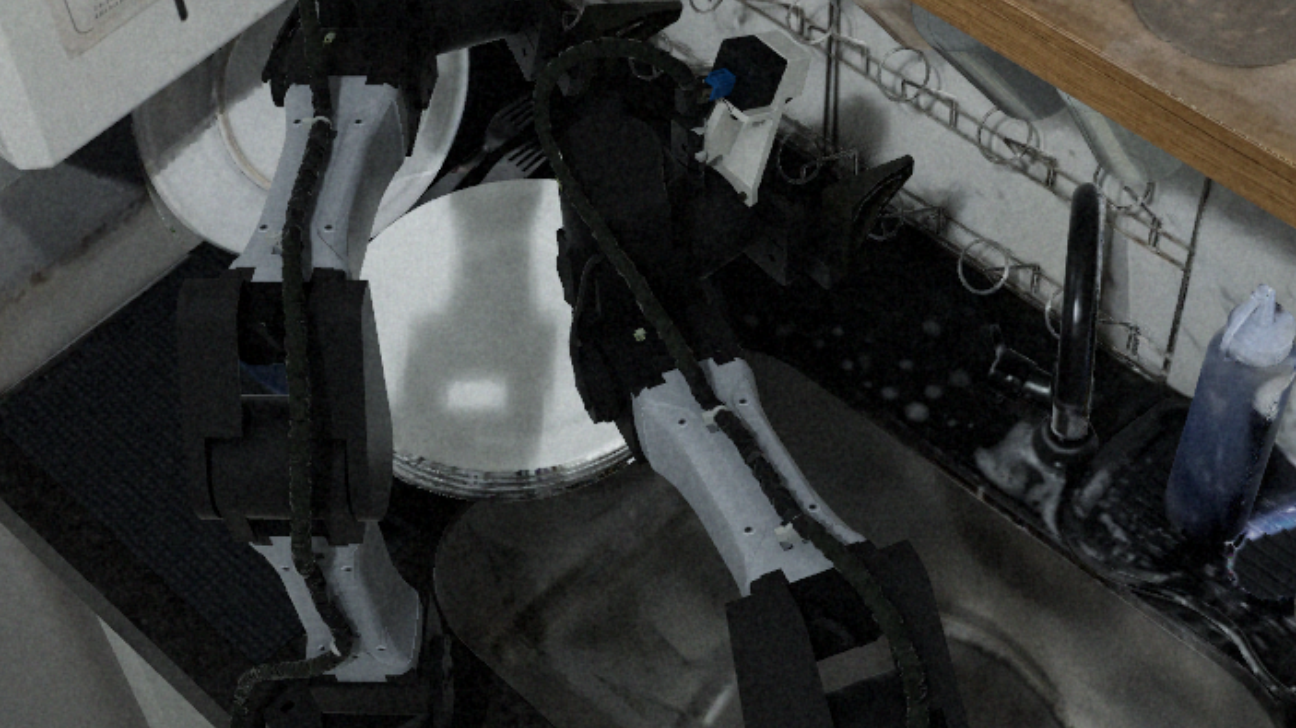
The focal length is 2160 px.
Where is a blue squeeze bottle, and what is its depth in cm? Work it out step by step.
Position in the image: (1252, 422)
Edges: (1185, 424), (1271, 449)
Size in pixels = √((1271 - 1185)² + (449 - 424)²) = 90 px
Actual size ≈ 5.7 cm
Depth = focal length · actual size / size in pixels = 2160 · 5.7 / 90 = 136.8 cm
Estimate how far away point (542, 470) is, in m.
1.47
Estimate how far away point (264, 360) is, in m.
1.08
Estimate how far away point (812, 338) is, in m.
1.60
